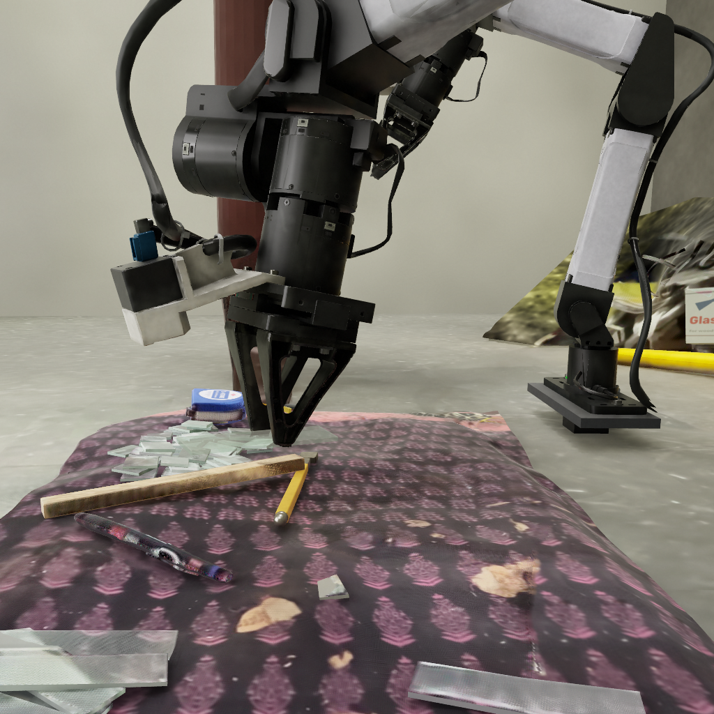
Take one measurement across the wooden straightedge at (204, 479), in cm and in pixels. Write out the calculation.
Real span ≈ 21.2 cm
Edges: (41, 508), (304, 462)
Span in pixels = √((304 − 41)² + (508 − 462)²) = 267 px
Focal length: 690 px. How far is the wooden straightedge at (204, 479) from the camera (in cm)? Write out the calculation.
Distance from the camera = focal length × real span / span in pixels = 690 × 21.2 / 267 = 54.8 cm
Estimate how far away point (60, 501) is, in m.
0.508
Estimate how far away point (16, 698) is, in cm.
29.8
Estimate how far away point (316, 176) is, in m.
0.417
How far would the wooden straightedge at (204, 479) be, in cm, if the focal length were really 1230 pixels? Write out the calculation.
Distance from the camera = focal length × real span / span in pixels = 1230 × 21.2 / 267 = 97.7 cm
